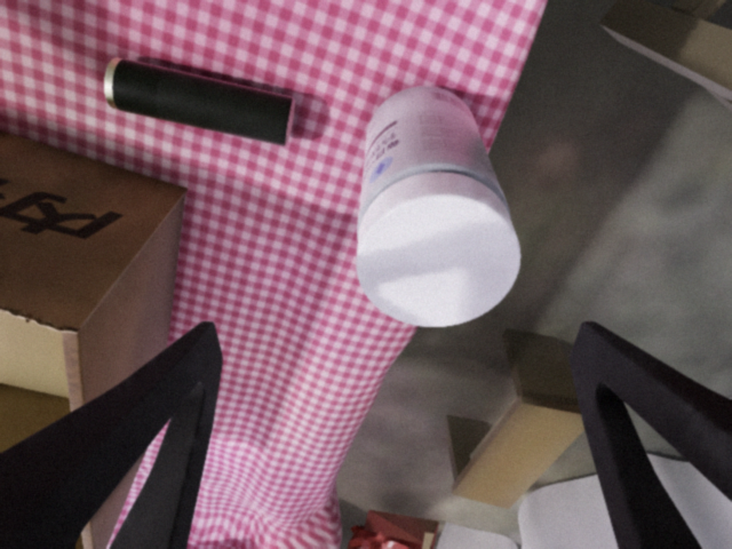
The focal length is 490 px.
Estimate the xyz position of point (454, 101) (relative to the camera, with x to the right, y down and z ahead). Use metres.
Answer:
(0.037, -0.071, 0.204)

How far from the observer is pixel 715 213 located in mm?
723

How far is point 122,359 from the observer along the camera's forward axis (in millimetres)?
219

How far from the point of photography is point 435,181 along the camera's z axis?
0.14 m

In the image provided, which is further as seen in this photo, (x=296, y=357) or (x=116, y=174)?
(x=296, y=357)

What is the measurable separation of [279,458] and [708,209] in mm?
702

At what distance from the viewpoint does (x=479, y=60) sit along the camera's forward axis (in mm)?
208

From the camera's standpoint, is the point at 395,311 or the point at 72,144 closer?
the point at 395,311

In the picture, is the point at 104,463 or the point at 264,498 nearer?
the point at 104,463

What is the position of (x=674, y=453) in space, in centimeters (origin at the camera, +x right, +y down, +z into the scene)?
(67.1, 39.0, 107.7)

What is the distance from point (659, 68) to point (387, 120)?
0.58m

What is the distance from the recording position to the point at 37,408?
13.28 inches

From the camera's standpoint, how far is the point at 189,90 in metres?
0.20

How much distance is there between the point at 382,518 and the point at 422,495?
0.425ft

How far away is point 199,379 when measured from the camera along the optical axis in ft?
0.36

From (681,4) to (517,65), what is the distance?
388mm

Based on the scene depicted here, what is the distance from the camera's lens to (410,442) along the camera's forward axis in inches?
42.87
